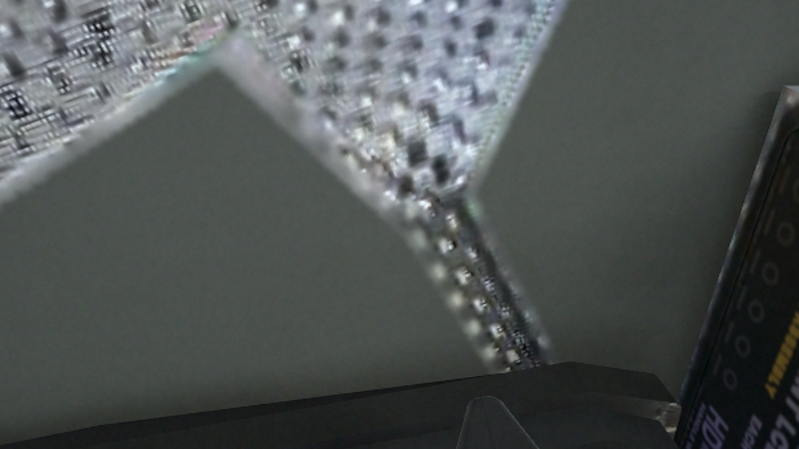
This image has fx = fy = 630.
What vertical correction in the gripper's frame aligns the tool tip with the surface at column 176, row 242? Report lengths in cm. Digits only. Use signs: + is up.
+1.5
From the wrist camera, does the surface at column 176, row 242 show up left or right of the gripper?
left
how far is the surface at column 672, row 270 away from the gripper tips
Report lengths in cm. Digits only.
7.9
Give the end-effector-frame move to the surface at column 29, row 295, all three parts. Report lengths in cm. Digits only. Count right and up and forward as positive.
[-8.7, +0.6, +3.0]
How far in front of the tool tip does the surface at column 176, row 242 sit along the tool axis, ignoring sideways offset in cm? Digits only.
3.5
